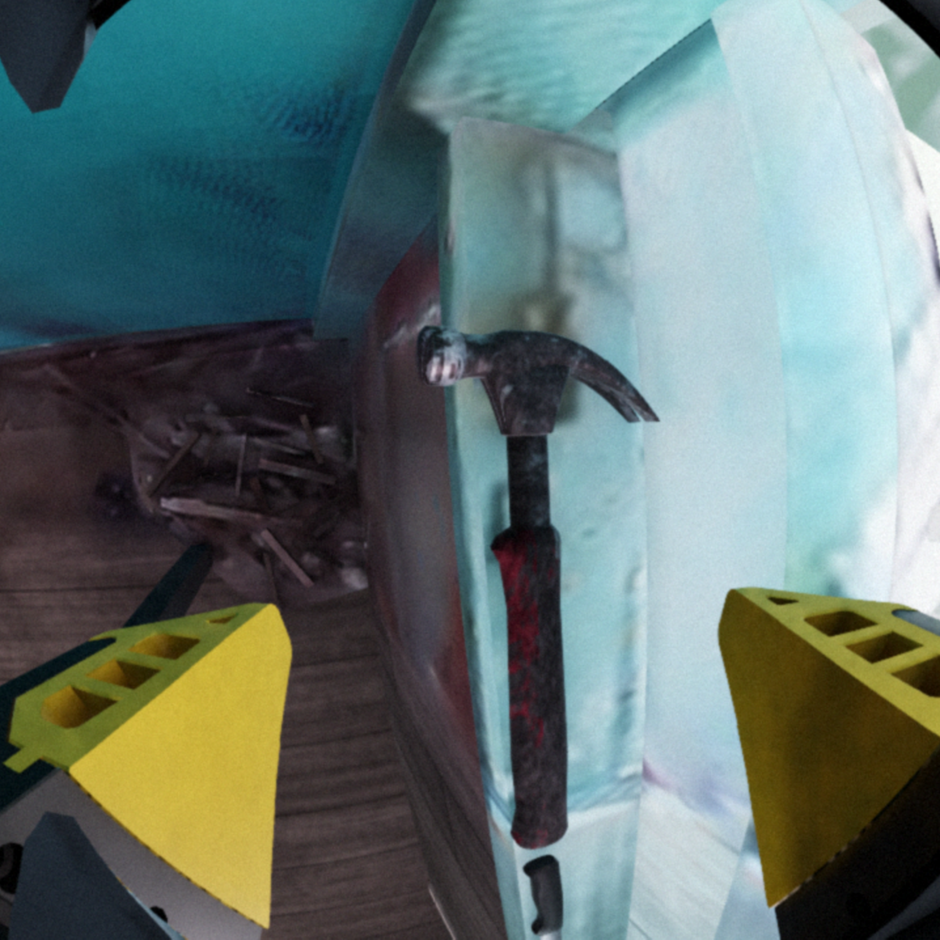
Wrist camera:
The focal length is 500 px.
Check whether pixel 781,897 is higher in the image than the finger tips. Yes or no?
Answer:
no
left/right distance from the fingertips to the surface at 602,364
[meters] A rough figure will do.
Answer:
0.05 right
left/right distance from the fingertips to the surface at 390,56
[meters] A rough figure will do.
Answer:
0.06 left
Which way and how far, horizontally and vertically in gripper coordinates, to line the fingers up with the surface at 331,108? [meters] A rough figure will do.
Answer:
0.11 left and 0.17 up
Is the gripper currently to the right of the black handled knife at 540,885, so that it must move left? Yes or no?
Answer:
no
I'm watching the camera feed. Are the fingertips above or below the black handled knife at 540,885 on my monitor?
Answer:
above
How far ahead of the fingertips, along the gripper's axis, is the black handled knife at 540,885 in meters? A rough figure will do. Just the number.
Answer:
0.04
